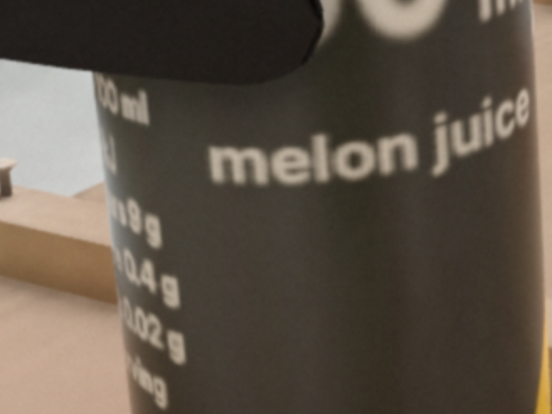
I want to know how far the point at x=19, y=53 is from the camera. Measure in centimetres.
21.0
In terms of distance to the camera, which is greater: the point at x=529, y=349 or the point at x=37, y=226?
point at x=37, y=226
What's the length of the vector from the point at x=212, y=46 to the point at x=253, y=9, in centimetres?
0.6
depth from camera for the point at x=253, y=9
Measure in centimetres.
21.3
Estimate the distance from the camera to the point at x=143, y=127. Measure in centimetres.
23.3
i need the depth for the point at x=212, y=46
Measure in centimetres.
21.4
Checking: how far is the point at x=305, y=372 from my camera right now, in centimetres?
23.4
